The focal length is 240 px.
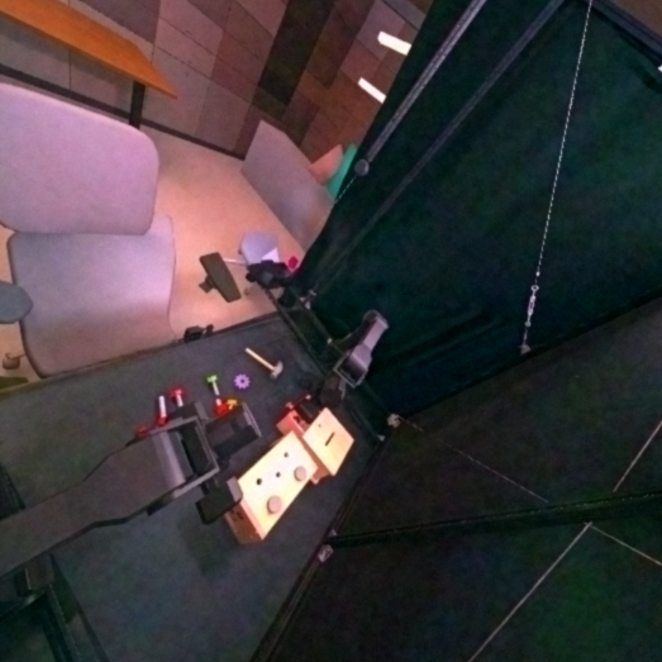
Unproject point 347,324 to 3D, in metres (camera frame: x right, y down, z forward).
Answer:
(0.086, -0.041, 1.234)

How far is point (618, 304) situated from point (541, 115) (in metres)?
0.585

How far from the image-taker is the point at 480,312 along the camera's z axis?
2.837 feet

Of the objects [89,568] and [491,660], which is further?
[89,568]

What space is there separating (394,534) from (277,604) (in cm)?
33.1

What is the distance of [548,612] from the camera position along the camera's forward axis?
29.8 centimetres

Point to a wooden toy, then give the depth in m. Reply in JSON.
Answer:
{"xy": [287, 456], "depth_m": 0.677}

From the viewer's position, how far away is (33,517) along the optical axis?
0.207 m

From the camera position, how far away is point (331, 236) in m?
1.225

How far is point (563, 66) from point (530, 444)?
96.8 cm

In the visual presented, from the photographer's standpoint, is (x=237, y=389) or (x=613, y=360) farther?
(x=237, y=389)

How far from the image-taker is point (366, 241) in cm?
103.2

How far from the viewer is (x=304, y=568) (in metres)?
0.668

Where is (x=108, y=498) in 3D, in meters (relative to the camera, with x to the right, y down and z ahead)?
(-0.201, 0.149, 0.232)

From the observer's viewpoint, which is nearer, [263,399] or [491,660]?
[491,660]

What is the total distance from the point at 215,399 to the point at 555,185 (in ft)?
3.882

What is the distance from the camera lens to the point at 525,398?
66.3 centimetres

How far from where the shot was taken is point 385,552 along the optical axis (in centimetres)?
55.3
